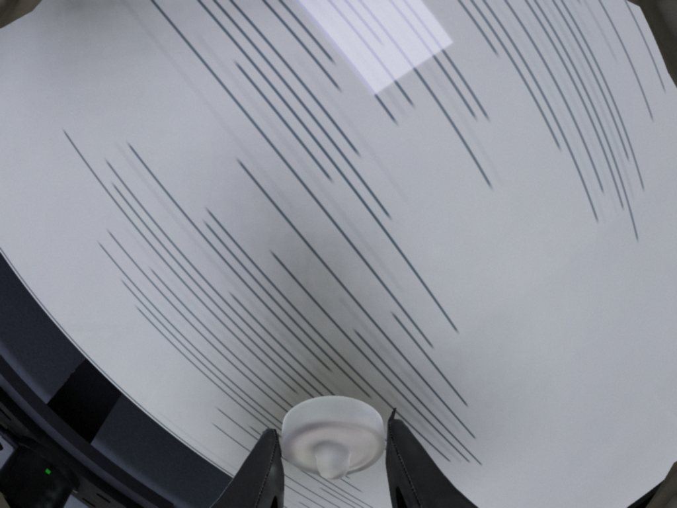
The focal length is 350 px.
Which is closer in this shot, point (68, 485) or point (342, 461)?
point (342, 461)

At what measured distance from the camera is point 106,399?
0.870 ft

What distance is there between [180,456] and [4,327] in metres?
0.421

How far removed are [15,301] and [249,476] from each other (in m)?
0.684

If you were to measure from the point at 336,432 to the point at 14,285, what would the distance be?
2.335 feet

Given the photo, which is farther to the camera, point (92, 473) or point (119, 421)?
point (119, 421)

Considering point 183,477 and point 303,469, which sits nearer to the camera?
point 303,469

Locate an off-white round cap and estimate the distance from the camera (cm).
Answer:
(346, 435), 8.5 cm

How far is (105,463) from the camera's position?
0.672 feet

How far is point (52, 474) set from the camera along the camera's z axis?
172 mm

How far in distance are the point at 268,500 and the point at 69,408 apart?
280 millimetres

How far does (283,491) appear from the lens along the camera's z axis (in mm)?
84

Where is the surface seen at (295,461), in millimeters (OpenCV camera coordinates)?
(-12, 60, 90)

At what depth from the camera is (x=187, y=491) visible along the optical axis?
0.537 meters

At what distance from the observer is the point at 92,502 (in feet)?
0.690

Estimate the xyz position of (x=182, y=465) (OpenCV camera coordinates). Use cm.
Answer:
(-31.4, 42.6, 57.0)

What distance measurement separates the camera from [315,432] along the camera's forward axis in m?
0.084

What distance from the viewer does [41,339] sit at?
463 millimetres
